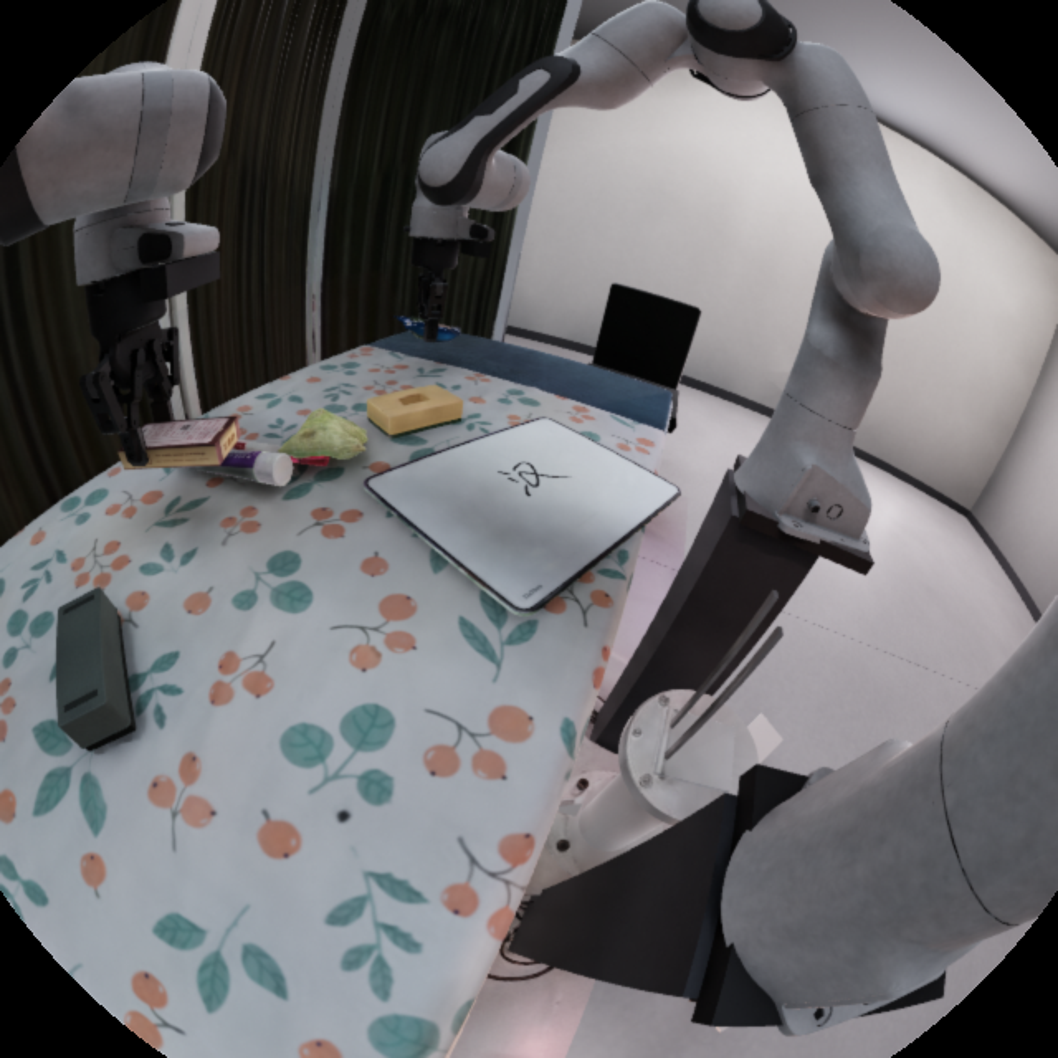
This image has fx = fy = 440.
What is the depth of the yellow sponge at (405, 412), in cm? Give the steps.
True span ≈ 12.5 cm
Opposite edges: (368, 421), (462, 400)
Apparent span = √((462 − 368)² + (421 − 400)²) = 96 px
Distance from the camera = focal length × true span / apparent span = 440 × 12.5 / 96 = 57.3 cm
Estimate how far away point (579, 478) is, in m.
0.499
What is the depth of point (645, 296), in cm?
169.5
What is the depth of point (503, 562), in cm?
36.9
